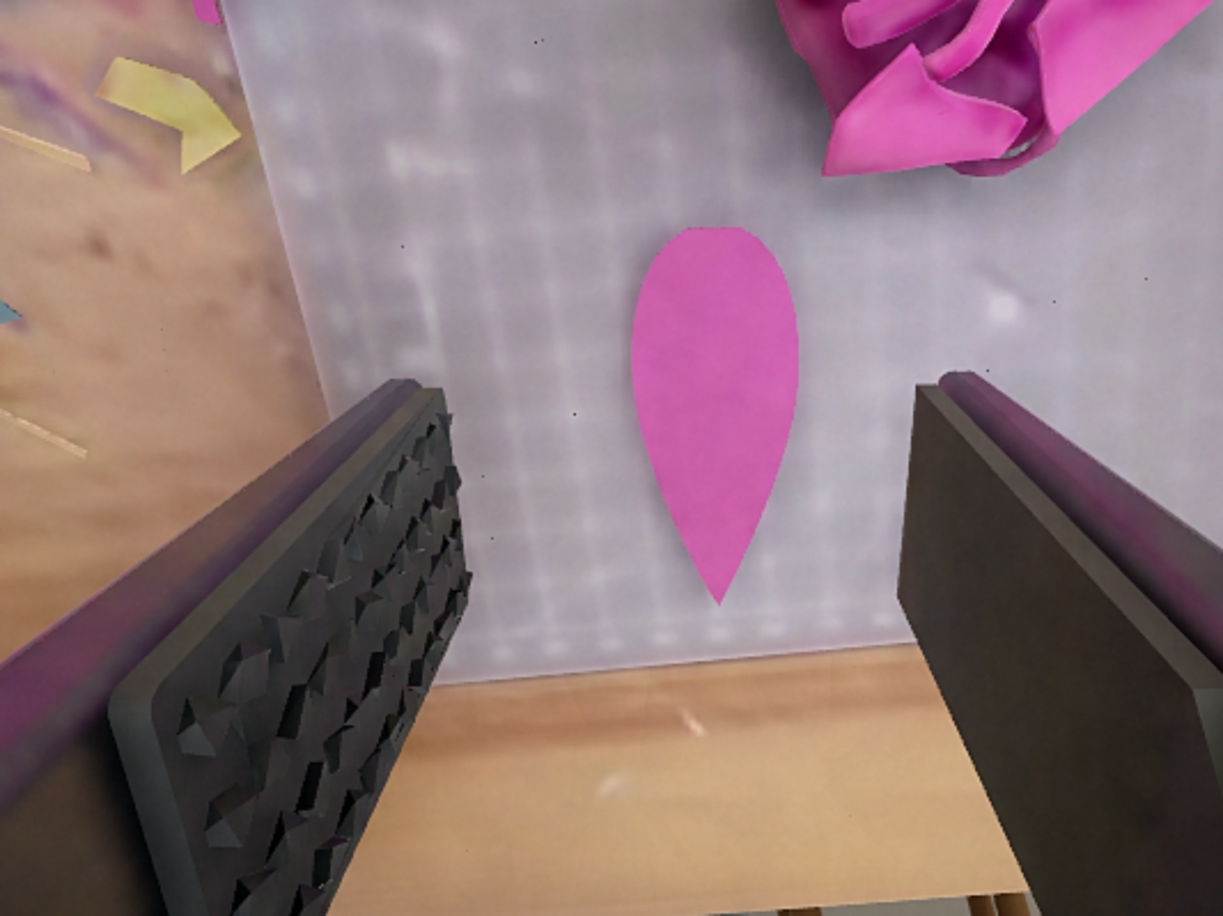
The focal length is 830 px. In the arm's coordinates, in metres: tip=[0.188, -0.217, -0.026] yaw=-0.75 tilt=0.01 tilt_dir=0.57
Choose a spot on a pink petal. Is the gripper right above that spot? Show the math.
Pink petal: pixel (733, 290)
Where the gripper would land: (681, 374)
Error right in the image ≈ 0.008 m
Error up in the image ≈ 0.013 m
Image right, in the arm's axes = (cos(yaw), sin(yaw)) = (cos(-0.75), sin(-0.75)) = (0.732, -0.682)
Image up, in the arm's axes = (-sin(yaw), cos(yaw)) = (0.682, 0.732)
Move = error right × image right + error up × image up = 0.008 × (0.732, -0.682) + 0.013 × (0.682, 0.732) = (0.015, 0.004) m
Target = tip + move = (0.188, -0.217) + (0.015, 0.004) = (0.203, -0.213) m
Length of the move = √(0.015² + 0.004²) = 0.016 m
Lined up (within 0.02 m)? 0.016 < 0.02, so yes
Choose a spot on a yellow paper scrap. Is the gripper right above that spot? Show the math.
Yellow paper scrap: pixel (170, 109)
Where the gripper would land: (681, 374)
Error right in the image ≈ -0.074 m
Error up in the image ≈ 0.041 m
Image right, in the arm's axes = (cos(yaw), sin(yaw)) = (cos(-0.75), sin(-0.75)) = (0.732, -0.682)
Image up, in the arm's axes = (-sin(yaw), cos(yaw)) = (0.682, 0.732)
Move = error right × image right + error up × image up = -0.074 × (0.732, -0.682) + 0.041 × (0.682, 0.732) = (-0.026, 0.080) m
Target = tip + move = (0.188, -0.217) + (-0.026, 0.080) = (0.162, -0.137) m
Length of the move = √((-0.026)² + 0.080²) = 0.084 m
Lined up (within 0.02 m)? 0.084 ≥ 0.02, so no
